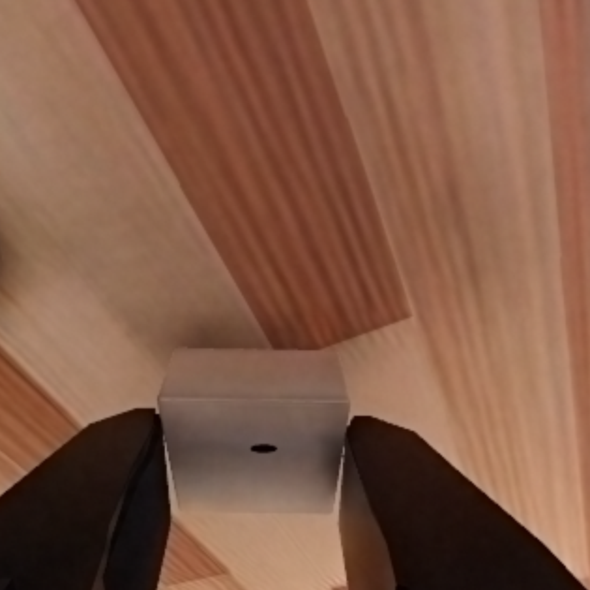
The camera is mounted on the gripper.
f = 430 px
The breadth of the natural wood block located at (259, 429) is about 1.1 inches.
